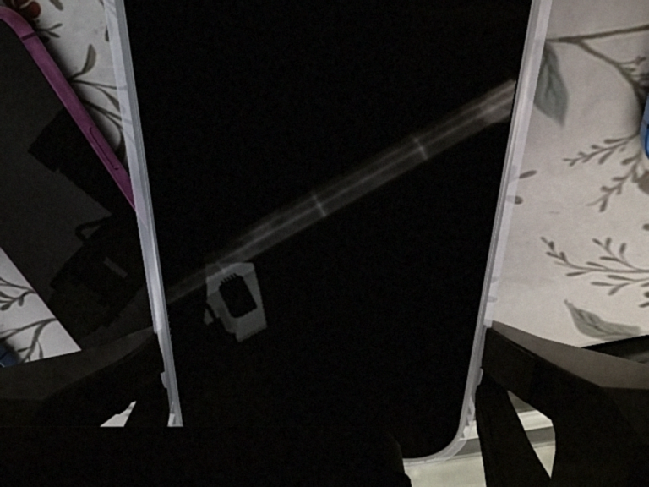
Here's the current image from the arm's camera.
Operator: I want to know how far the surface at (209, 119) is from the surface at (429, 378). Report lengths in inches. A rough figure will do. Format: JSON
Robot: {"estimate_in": 3}
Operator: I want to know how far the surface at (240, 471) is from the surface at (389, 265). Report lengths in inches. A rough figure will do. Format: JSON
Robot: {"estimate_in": 3}
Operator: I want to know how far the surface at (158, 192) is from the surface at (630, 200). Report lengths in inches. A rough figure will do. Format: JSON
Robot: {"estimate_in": 6}
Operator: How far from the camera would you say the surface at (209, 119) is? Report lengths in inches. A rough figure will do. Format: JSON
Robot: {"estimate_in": 5}
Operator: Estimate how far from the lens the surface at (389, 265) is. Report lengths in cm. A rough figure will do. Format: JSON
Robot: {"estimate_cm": 13}
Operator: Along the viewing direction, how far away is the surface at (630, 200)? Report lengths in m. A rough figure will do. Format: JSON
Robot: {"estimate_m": 0.20}
